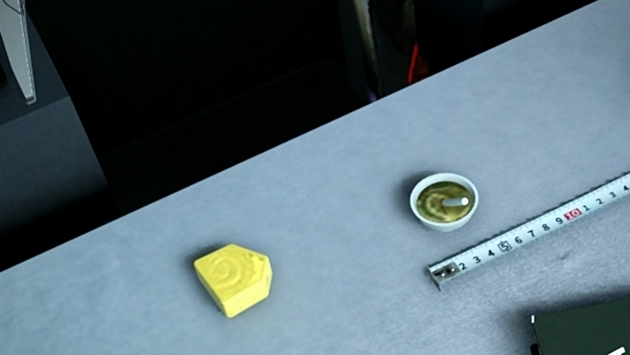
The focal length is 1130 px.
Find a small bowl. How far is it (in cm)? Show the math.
Location: (458, 196)
Endpoints: (411, 202), (477, 202)
Size in the image = 477 - 411 = 66 px
Real size ≈ 4.2 cm
Depth = focal length * real size / size in the image = 1130 * 4.2 / 66 = 71.9 cm
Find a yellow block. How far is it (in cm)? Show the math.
Location: (251, 280)
Endpoints: (208, 292), (267, 257)
Size in the image = sqrt((267 - 208)^2 + (292 - 257)^2) = 69 px
Real size ≈ 4.4 cm
Depth = focal length * real size / size in the image = 1130 * 4.4 / 69 = 72.1 cm
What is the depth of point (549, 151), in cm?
75.6
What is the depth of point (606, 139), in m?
0.755
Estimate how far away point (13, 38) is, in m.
0.461
